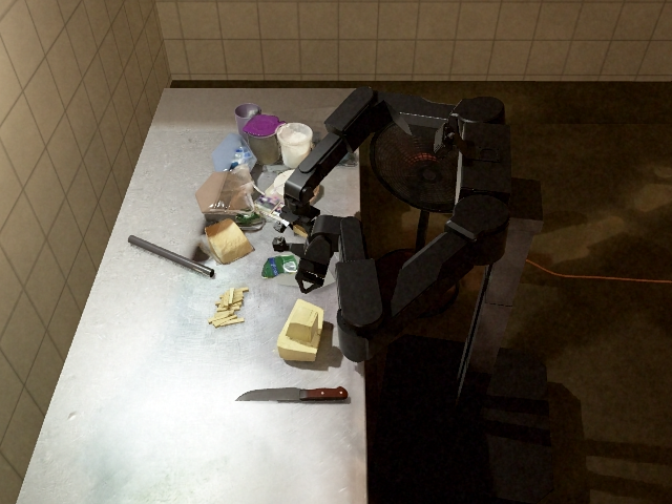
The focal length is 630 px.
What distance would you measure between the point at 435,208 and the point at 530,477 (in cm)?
101.3

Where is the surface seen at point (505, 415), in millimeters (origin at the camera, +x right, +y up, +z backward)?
(607, -584, -2267)

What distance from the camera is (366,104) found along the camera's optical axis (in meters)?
1.790

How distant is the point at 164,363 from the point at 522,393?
4.436ft

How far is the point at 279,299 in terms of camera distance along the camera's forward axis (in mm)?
1760

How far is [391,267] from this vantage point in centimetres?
304.8

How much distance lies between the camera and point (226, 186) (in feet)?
6.541

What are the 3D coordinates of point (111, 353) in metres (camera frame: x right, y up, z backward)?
(-0.579, -0.262, -1.637)

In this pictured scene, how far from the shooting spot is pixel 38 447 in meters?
1.459

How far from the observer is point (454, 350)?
8.080 feet

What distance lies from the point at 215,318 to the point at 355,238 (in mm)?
552

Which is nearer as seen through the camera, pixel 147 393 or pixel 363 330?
pixel 363 330

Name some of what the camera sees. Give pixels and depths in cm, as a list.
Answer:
- tan wedge-shaped block (230,236): 187.2 cm
- light blue packet (225,155): 210.9 cm
- brownish plastic bag (223,197): 195.6 cm
- container (268,151): 213.3 cm
- pale yellow block (293,352): 158.7 cm
- knife (341,395): 153.0 cm

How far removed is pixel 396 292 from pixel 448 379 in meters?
1.245

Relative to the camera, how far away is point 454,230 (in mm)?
1332

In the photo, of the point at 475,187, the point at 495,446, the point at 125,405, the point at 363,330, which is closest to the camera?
the point at 363,330

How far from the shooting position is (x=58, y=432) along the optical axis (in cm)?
148.5

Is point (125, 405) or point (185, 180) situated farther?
point (185, 180)
